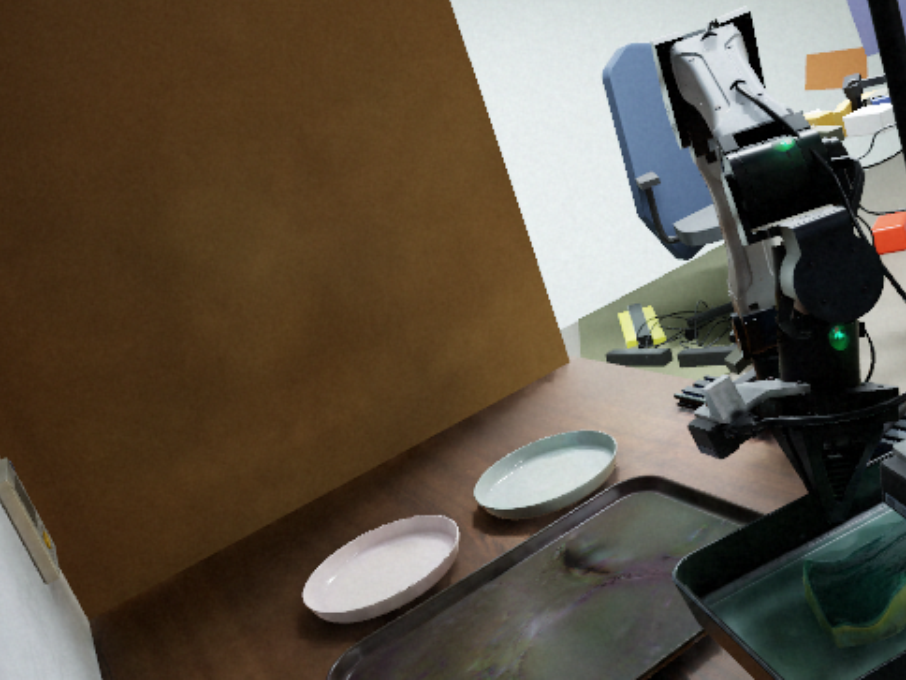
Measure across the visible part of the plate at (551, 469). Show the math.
Actual size ≈ 18.4 cm
Edges: (477, 503), (617, 447)
Apparent size = √((617 − 477)² + (503 − 447)²) = 151 px
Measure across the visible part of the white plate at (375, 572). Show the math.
Actual size ≈ 18.3 cm
Edges: (307, 608), (458, 532)
Apparent size = √((458 − 307)² + (608 − 532)²) = 169 px
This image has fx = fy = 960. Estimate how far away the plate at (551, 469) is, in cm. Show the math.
Distance = focal length × actual size / apparent size = 960 × 18.4 / 151 = 117.0 cm
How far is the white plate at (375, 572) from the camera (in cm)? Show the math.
Distance = focal length × actual size / apparent size = 960 × 18.3 / 169 = 104.0 cm
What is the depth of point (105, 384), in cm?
123.7
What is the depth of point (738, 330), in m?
1.054
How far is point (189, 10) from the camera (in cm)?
125.1
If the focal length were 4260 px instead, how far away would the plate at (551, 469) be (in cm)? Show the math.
Distance = focal length × actual size / apparent size = 4260 × 18.4 / 151 = 519.1 cm
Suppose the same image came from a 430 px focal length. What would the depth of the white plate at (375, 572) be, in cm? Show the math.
Distance = focal length × actual size / apparent size = 430 × 18.3 / 169 = 46.6 cm
